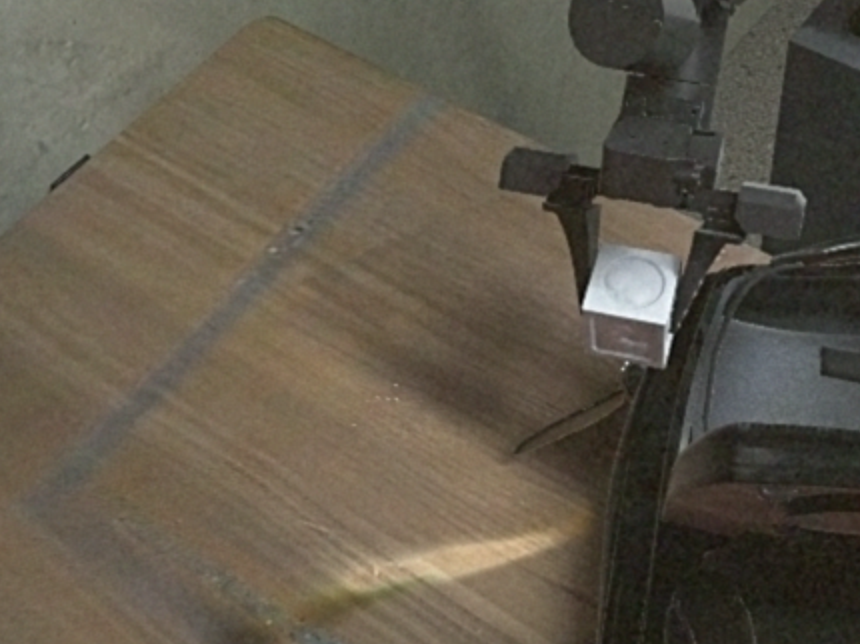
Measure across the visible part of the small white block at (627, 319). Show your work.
Physical span ≈ 7.2 cm
Edges: (620, 359), (640, 250)
Apparent span = √((640 − 620)² + (359 − 250)²) = 111 px
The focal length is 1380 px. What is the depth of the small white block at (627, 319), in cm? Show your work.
Depth = focal length × physical span ÷ apparent span = 1380 × 7.2 ÷ 111 = 89.5 cm
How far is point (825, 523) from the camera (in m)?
0.68
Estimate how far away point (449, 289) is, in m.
1.11
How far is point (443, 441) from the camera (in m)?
1.02
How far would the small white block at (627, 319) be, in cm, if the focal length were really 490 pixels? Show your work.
Depth = focal length × physical span ÷ apparent span = 490 × 7.2 ÷ 111 = 31.8 cm
